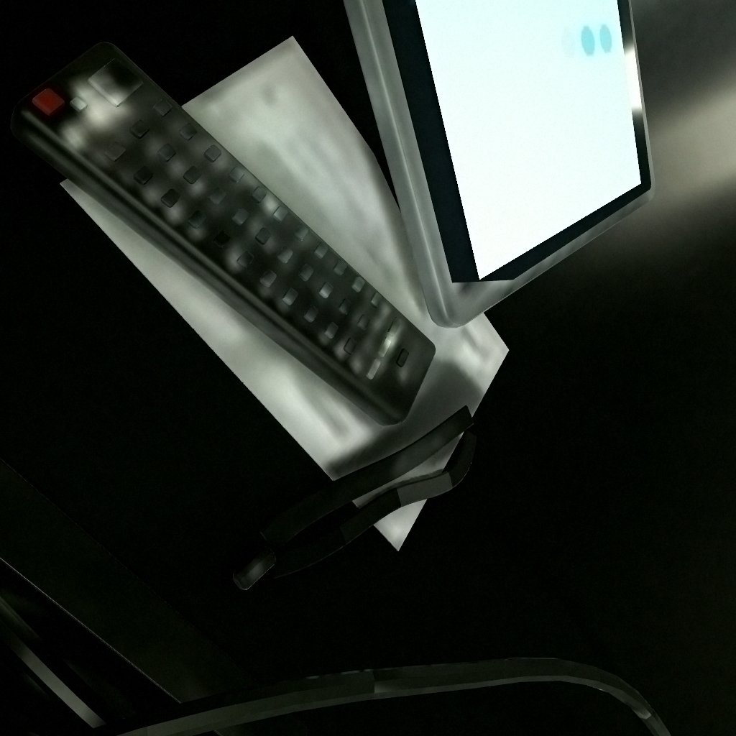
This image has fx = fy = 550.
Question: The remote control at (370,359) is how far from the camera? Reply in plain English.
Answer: Roughly 225 mm.

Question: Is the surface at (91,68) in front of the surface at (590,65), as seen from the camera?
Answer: yep

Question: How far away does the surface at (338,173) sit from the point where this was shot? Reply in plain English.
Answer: Around 257 mm.

